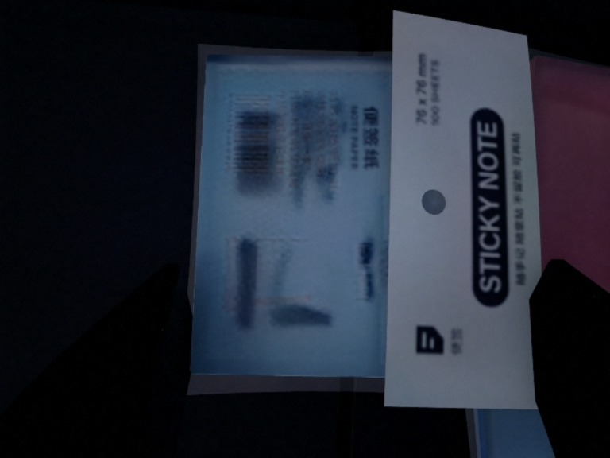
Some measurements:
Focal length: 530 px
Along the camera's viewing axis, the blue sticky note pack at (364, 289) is 4.8 inches out.
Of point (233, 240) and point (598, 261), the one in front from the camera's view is point (233, 240).
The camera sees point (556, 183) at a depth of 7.7 inches.
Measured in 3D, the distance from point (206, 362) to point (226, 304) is 0.5 inches.
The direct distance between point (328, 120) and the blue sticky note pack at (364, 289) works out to 1.6 inches.
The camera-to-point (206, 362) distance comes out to 4.7 inches.
